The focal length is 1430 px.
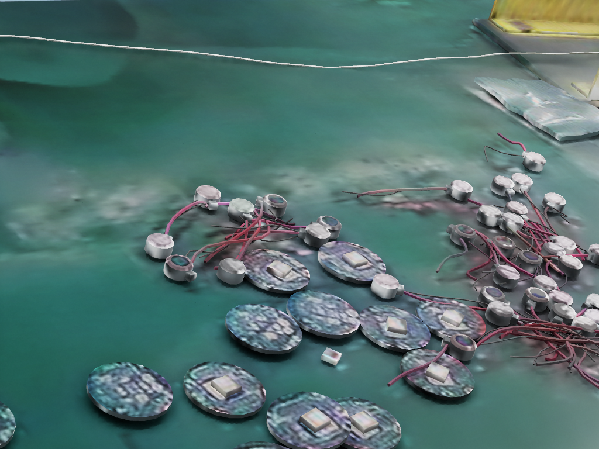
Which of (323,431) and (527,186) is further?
(527,186)

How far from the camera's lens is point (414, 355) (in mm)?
395

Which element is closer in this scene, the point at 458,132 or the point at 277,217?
the point at 277,217

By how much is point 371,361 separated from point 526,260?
8.7 centimetres

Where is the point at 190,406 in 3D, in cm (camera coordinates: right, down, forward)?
(-2.7, 4.5, 35.3)

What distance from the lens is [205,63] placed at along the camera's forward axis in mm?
533

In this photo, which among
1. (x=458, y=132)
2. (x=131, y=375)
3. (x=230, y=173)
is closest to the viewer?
(x=131, y=375)

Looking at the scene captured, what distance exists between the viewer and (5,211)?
408 mm

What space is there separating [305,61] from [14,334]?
23.3cm

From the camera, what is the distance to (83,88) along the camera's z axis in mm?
488

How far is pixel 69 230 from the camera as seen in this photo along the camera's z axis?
0.408 meters

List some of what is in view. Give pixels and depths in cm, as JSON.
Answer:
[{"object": "clear plastic bag", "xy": [530, 96], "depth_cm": 57.8}, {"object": "small short cylinder", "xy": [233, 270], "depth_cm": 40.3}, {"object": "mottled round disc", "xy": [444, 375], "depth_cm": 38.7}]

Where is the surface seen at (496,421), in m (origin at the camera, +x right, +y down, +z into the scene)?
(0.053, 0.053, 0.382)

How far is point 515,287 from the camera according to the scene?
0.446 m

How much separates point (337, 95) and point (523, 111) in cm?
7.8

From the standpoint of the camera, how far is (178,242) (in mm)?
418

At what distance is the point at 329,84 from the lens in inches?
21.53

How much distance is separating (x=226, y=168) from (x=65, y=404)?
143 mm
